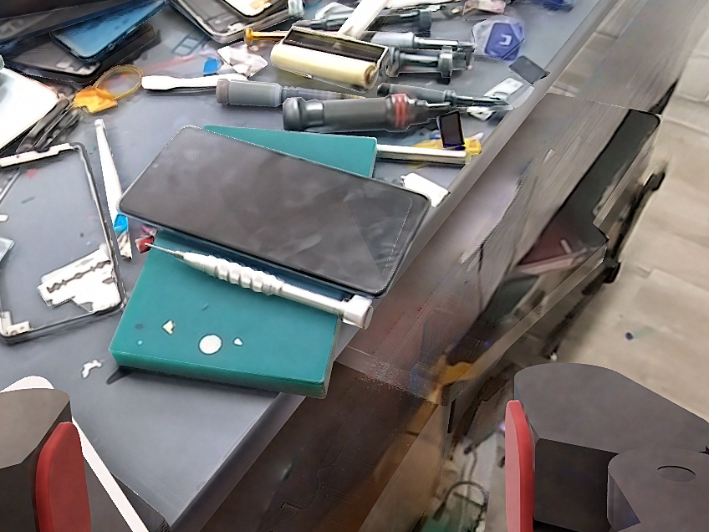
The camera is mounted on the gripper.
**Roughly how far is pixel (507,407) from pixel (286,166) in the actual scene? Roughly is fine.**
approx. 0.29m

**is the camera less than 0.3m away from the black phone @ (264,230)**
no

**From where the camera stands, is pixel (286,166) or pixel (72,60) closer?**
pixel (286,166)

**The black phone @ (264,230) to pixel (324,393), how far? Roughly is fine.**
approx. 0.09m

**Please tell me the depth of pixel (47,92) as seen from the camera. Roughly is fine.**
approx. 0.52m

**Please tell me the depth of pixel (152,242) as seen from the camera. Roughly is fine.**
approx. 0.43m

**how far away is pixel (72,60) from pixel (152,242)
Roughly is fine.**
approx. 0.18m

